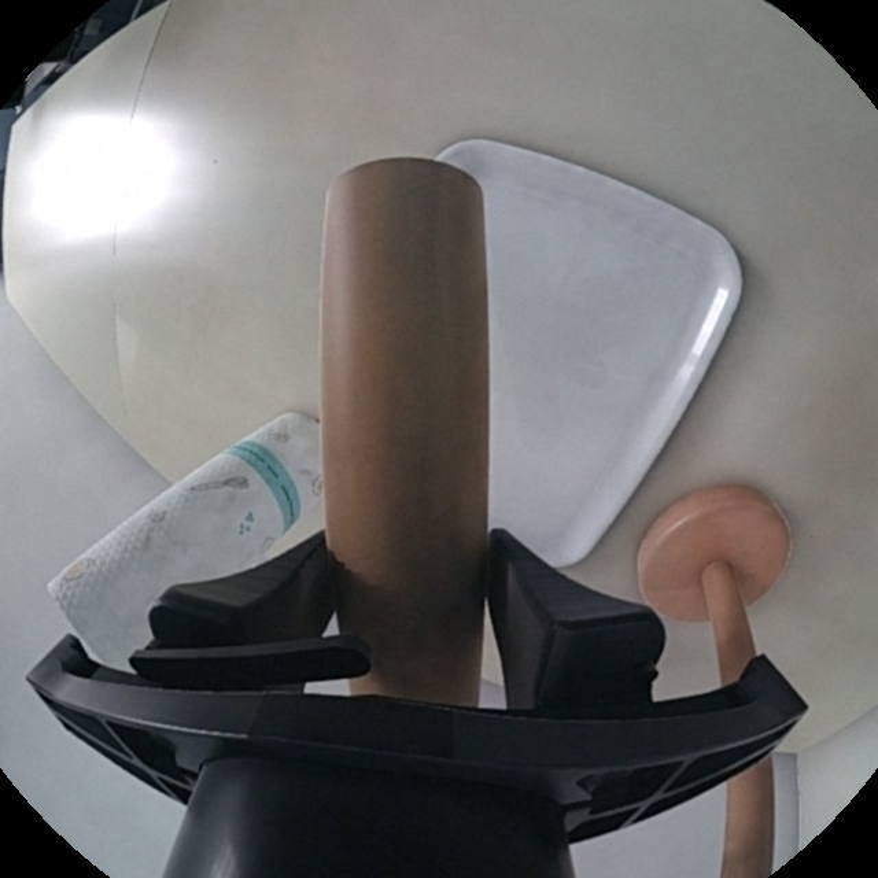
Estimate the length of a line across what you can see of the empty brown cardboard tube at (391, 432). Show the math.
Actual size ~ 4.5 cm
Endpoints: (319, 432), (489, 432)
Size in pixels = 489 - 319 = 170 px
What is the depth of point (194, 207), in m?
0.260
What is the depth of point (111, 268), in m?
0.343
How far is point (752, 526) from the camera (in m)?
0.192
